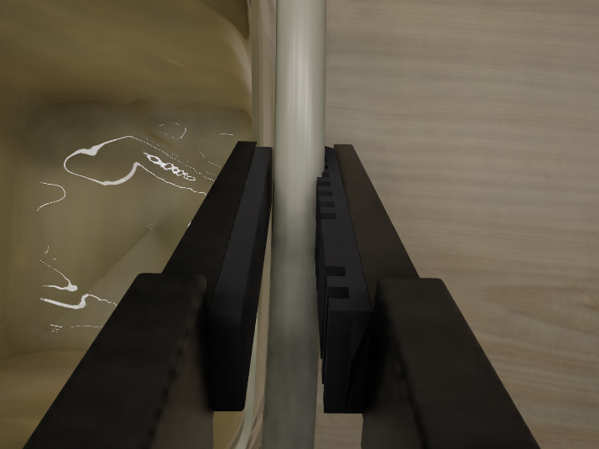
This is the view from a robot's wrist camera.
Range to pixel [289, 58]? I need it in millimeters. 79 mm.
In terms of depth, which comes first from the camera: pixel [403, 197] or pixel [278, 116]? Pixel [278, 116].
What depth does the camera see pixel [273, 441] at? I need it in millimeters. 79 mm.
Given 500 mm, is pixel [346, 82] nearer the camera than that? Yes.
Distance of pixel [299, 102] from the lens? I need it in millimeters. 79 mm.
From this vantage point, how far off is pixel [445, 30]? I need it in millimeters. 275 mm.
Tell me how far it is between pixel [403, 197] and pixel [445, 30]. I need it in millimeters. 98 mm.
